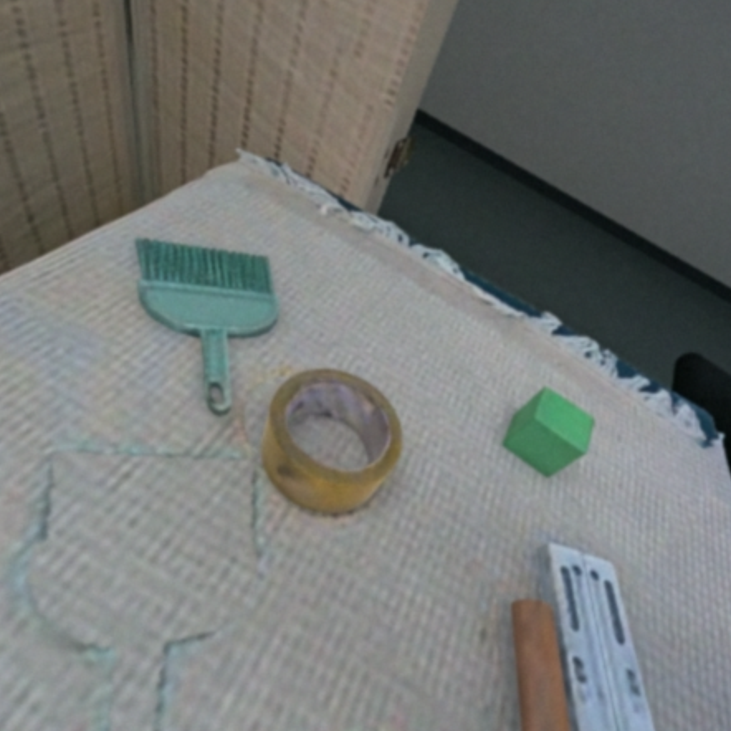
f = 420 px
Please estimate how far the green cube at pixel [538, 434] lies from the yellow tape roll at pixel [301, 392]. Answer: 21.4 centimetres
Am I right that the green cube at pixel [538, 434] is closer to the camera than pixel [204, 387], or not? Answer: No
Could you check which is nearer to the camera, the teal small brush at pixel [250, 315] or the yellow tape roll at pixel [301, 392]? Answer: The yellow tape roll
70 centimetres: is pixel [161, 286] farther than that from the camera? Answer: No
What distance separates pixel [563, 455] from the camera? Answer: 36.8 centimetres
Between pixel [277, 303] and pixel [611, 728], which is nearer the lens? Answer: Pixel [611, 728]
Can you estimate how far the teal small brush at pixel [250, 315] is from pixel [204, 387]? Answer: 9.2 centimetres
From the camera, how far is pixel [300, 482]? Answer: 26.6 centimetres
